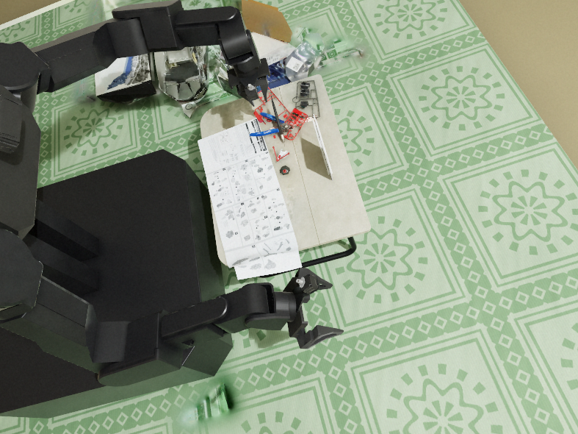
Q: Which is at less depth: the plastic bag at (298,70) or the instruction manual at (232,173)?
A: the instruction manual
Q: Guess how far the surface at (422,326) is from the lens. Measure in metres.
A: 1.20 m
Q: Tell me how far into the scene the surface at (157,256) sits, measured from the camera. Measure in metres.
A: 1.16 m
